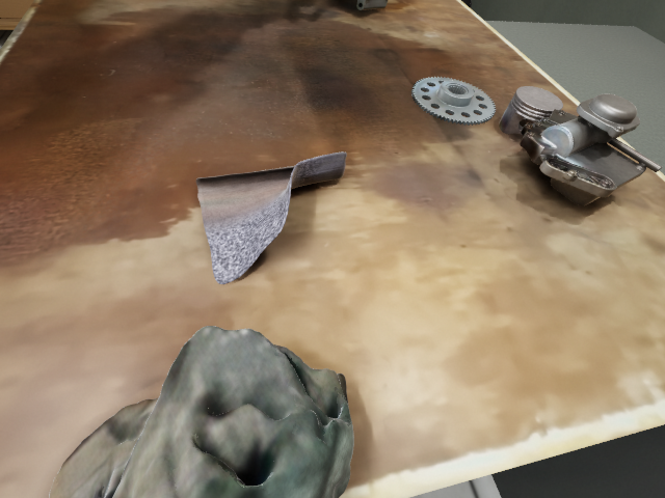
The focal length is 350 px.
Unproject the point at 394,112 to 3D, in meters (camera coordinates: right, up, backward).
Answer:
(0.072, 0.159, -0.405)

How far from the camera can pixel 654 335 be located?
256mm

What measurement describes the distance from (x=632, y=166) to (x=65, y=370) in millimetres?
474

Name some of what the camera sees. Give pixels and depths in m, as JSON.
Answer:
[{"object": "silver gear wheel", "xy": [459, 103], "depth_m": 0.417}, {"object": "curled grey sandpaper", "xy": [258, 209], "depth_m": 0.280}]

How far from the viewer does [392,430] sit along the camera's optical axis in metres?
0.198

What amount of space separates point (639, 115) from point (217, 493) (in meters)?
0.773

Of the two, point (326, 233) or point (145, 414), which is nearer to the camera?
point (145, 414)

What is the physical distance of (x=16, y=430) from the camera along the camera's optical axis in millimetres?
178

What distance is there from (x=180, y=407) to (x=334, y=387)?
71 mm

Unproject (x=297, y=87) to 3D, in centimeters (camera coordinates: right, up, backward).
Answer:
(-4.2, 19.3, -41.5)

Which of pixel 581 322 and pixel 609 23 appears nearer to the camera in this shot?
pixel 581 322

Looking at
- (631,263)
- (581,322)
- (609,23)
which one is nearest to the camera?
(581,322)

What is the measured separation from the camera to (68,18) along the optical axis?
457 millimetres

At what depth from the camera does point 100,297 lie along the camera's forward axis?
22.6cm

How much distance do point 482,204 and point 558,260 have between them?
0.078m

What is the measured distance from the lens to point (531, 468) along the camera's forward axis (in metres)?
0.668

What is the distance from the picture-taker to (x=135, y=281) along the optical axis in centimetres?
23.6

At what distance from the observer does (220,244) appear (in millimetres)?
258
